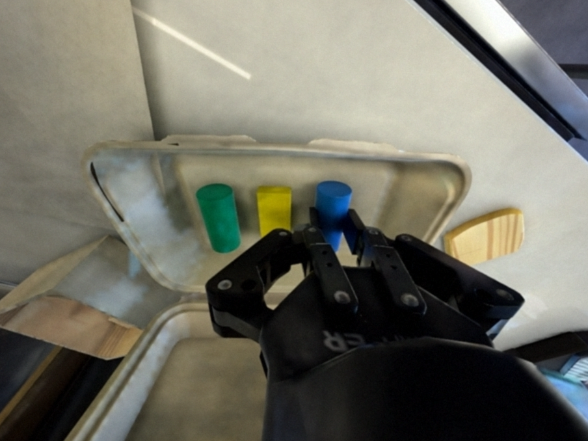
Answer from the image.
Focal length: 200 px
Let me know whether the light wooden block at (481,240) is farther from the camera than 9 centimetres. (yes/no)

yes

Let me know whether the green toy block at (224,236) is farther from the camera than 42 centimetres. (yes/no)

no

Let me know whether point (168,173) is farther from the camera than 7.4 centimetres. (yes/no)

yes

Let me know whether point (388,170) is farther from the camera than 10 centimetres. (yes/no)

yes

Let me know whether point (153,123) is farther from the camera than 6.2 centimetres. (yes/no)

yes

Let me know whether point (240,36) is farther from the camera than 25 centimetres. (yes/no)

no

